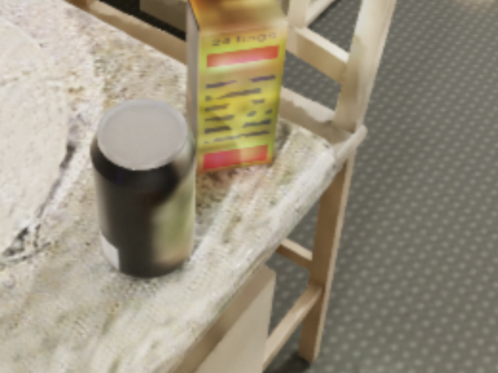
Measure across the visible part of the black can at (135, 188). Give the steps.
True span ≈ 6.3 cm
Opposite edges: (94, 188), (194, 188)
Span in pixels = 194 - 94 = 100 px
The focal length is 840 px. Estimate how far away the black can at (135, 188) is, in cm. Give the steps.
Depth = focal length · true span / span in pixels = 840 · 6.3 / 100 = 52.9 cm
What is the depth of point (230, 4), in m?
0.569
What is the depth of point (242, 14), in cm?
56.2
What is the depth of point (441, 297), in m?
1.697
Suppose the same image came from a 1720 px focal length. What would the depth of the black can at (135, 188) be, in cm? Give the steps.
Depth = focal length · true span / span in pixels = 1720 · 6.3 / 100 = 108.4 cm
